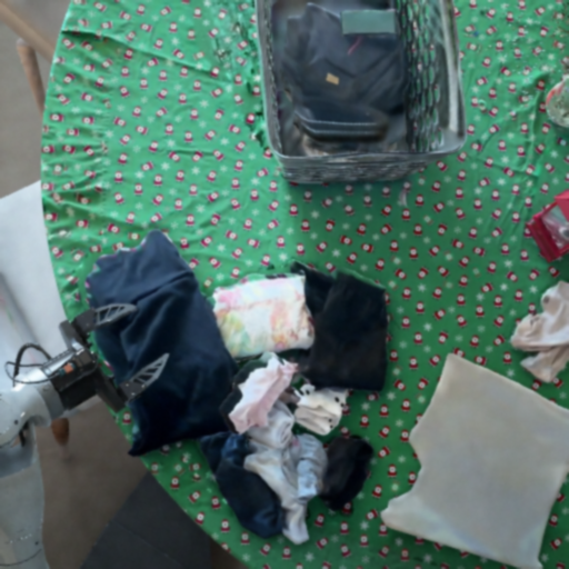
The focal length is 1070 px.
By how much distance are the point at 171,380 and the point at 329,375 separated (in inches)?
10.26

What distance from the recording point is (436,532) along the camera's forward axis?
178.6 centimetres

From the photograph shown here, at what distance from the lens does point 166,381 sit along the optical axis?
1.747m

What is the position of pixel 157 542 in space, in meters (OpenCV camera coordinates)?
(-0.286, 0.581, 2.406)

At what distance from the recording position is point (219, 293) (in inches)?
70.94

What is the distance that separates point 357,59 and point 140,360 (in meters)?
0.633

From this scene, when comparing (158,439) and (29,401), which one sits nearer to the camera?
(29,401)

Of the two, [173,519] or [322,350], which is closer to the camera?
[322,350]

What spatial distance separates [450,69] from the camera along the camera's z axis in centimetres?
177.0

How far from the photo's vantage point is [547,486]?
5.982 feet

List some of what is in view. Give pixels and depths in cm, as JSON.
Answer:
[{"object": "grey laundry basket", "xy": [275, 40], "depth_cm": 194.4}, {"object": "dark clothes", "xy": [342, 101], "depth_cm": 182.8}, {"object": "folded black garment", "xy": [347, 325], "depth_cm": 179.1}, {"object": "flat white garment", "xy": [520, 461], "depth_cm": 182.7}, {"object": "folded pastel tie-dye garment", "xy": [239, 309], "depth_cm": 178.5}, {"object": "pink rolled garment", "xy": [266, 372], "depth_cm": 174.3}]

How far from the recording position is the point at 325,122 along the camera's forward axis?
182.8 centimetres

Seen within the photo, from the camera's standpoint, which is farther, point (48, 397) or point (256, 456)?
point (256, 456)

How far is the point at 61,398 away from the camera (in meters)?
1.452

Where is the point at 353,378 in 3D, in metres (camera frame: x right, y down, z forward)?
(0.117, 0.158, 1.800)

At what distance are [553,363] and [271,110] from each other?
2.159ft

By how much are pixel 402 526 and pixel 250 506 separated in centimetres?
25.7

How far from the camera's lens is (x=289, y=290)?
1.794 metres
